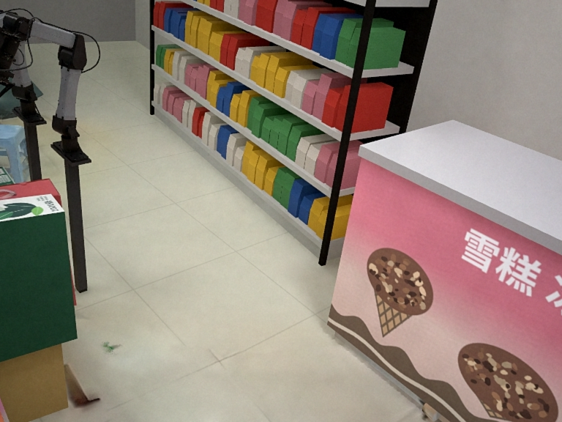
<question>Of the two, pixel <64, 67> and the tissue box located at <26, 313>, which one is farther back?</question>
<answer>pixel <64, 67></answer>
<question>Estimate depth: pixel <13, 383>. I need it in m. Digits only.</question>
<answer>1.75</answer>
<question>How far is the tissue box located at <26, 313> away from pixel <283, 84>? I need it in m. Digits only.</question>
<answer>1.81</answer>
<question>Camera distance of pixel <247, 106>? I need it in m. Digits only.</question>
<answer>3.30</answer>
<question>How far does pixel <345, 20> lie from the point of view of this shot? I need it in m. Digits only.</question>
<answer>2.48</answer>
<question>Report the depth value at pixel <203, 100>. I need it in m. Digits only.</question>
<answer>3.71</answer>
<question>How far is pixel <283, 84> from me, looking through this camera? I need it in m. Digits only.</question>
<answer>2.92</answer>
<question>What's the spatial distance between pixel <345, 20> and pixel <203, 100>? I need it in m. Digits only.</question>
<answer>1.49</answer>
